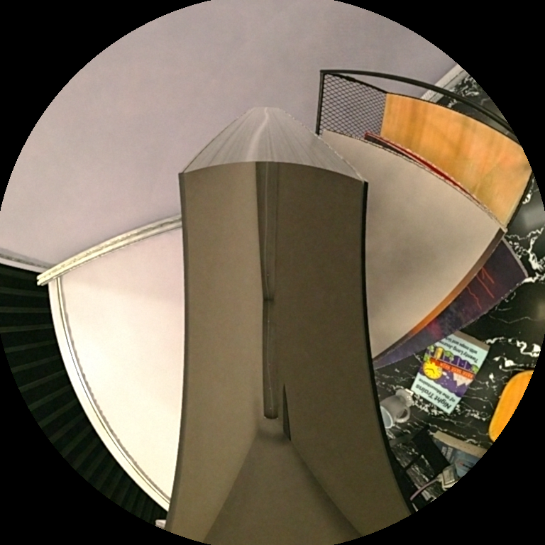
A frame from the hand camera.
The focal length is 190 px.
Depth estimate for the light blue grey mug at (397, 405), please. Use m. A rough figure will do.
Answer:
Close to 0.34 meters.
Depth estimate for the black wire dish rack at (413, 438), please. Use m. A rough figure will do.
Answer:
Close to 0.27 meters.
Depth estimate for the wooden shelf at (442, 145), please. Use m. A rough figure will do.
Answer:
Close to 0.09 meters.
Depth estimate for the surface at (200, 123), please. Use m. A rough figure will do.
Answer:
Close to 0.21 meters.
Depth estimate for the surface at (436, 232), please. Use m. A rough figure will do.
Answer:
Close to 0.07 meters.
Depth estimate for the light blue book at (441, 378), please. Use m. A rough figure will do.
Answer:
Close to 0.25 meters.
